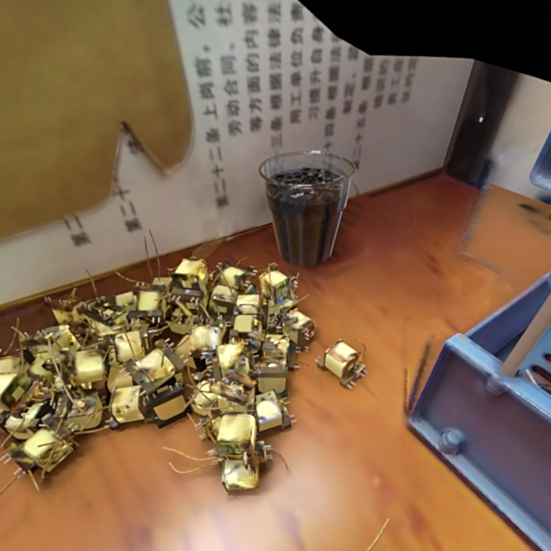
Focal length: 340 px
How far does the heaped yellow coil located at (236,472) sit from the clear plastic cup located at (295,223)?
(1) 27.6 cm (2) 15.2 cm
2
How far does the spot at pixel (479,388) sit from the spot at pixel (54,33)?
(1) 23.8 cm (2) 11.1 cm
1
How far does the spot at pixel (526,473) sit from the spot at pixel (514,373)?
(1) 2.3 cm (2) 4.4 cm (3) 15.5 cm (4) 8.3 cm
2
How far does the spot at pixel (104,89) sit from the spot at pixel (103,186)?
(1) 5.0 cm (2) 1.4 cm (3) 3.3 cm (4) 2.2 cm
1
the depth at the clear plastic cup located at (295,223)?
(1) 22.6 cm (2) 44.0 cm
1
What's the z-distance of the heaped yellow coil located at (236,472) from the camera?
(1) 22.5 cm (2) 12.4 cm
2
